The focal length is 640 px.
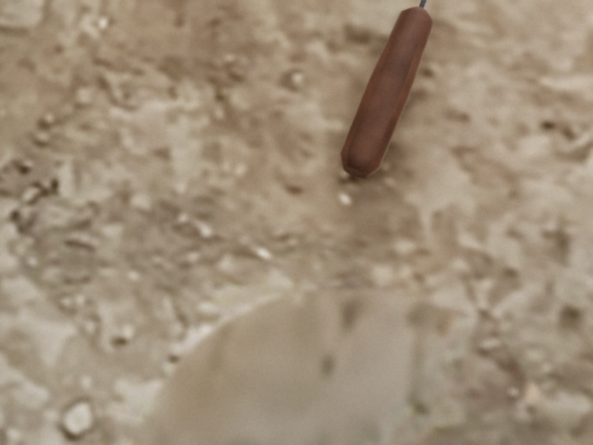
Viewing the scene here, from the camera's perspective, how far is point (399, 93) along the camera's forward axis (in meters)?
0.25

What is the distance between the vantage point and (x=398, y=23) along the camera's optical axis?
0.26 m

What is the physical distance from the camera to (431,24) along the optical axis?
26.3cm

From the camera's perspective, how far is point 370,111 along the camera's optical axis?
251 mm

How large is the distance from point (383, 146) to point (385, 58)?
0.04 meters

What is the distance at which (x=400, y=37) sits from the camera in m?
0.26

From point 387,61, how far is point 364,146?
37 millimetres

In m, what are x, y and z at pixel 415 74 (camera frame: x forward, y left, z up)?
(0.261, -0.049, 0.060)

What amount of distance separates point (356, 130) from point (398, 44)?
40mm

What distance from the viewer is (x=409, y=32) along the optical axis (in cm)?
25.8

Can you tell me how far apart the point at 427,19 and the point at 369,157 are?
0.06 meters

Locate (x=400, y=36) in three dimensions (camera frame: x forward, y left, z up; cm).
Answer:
(25.8, -4.2, 7.5)

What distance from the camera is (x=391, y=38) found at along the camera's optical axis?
261mm

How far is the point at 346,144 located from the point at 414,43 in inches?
1.97

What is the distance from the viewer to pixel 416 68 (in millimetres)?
259

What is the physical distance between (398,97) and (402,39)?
25 mm

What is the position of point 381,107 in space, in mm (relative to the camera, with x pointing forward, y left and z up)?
(251, -34, 45)

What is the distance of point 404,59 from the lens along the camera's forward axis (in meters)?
0.26
